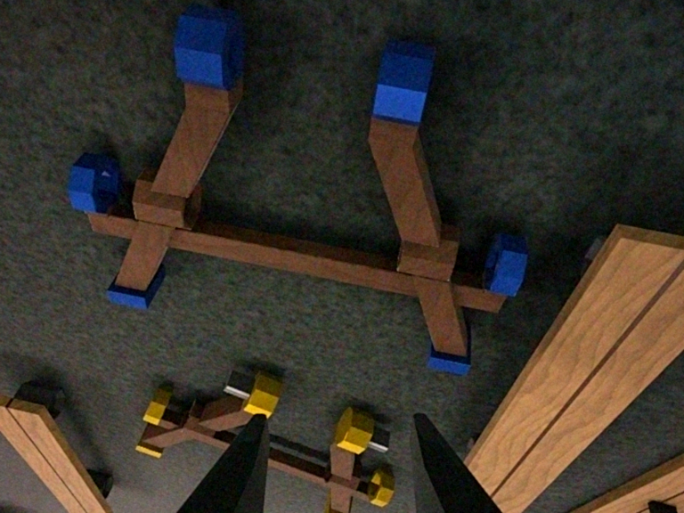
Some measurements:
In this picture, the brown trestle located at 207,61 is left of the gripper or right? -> left
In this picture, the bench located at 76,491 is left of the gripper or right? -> left
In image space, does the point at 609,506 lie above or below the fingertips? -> below
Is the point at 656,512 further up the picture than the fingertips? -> no
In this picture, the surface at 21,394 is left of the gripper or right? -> left
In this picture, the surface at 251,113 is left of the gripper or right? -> left
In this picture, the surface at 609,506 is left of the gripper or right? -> right
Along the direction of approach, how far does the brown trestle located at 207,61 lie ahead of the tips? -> about 39 mm
